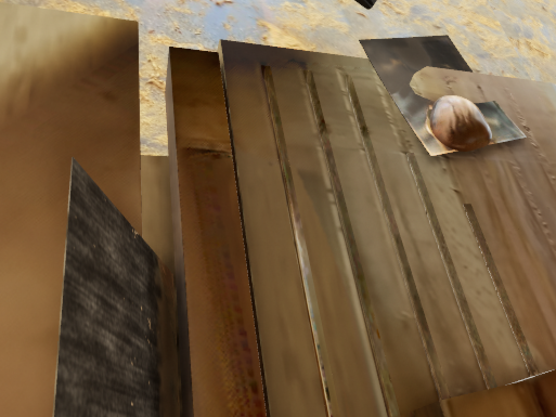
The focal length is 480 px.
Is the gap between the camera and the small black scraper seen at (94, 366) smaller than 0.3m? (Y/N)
Y
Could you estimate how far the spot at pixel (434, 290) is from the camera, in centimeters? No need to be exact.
26cm
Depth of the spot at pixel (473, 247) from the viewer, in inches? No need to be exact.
11in
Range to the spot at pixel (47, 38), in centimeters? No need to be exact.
29cm
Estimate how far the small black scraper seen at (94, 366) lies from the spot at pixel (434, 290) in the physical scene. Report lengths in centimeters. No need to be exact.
18cm
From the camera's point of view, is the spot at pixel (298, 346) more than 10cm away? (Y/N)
Y
